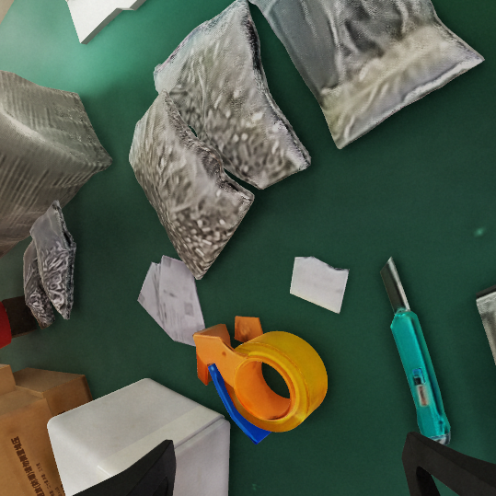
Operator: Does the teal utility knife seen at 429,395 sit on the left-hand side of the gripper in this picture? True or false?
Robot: False.
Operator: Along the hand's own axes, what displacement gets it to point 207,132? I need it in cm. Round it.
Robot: Left 7cm, up 14cm and forward 31cm.
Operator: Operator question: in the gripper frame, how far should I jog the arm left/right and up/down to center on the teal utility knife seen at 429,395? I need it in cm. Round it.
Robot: Right 15cm and down 10cm.
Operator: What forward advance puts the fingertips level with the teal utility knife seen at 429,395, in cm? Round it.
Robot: 17cm.
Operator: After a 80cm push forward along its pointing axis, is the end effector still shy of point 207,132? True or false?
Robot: False.
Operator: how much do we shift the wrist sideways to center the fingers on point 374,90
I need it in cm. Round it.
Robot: Right 9cm.
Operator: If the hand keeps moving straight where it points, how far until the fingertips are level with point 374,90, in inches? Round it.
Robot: 9in.
